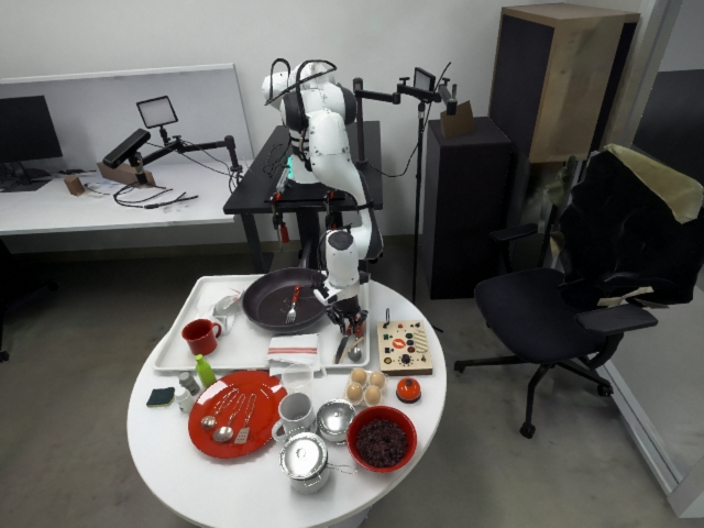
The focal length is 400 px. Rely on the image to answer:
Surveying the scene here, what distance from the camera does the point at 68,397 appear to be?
80.09 inches

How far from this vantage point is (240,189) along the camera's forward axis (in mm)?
1613

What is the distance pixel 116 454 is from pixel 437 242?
1856mm

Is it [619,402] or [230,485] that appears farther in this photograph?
[619,402]

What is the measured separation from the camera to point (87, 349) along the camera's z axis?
2306mm

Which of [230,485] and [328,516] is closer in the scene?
[328,516]

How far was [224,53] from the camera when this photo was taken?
2.233m

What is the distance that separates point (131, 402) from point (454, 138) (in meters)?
1.743

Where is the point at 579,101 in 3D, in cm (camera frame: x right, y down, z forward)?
(93.5, -66.8, 163.7)

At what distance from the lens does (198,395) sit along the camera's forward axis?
1.111 meters

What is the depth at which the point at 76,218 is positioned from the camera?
6.693 feet

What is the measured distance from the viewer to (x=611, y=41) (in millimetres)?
1513

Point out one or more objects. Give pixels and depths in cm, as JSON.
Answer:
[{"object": "wooden busy board", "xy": [393, 347], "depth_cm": 117.3}, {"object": "red plate", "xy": [257, 431], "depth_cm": 100.5}, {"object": "clear plastic cup", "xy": [298, 371], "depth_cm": 108.7}, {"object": "red bell", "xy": [404, 393], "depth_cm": 103.5}, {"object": "dark frying pan", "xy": [274, 300], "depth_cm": 140.7}]

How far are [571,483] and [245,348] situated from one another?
136.1 cm

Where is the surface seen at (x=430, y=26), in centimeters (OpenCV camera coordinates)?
(42.5, -128.0, 214.7)

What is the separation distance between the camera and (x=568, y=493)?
152.1 cm

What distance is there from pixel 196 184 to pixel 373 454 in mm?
1905

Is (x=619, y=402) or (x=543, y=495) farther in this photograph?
(x=619, y=402)
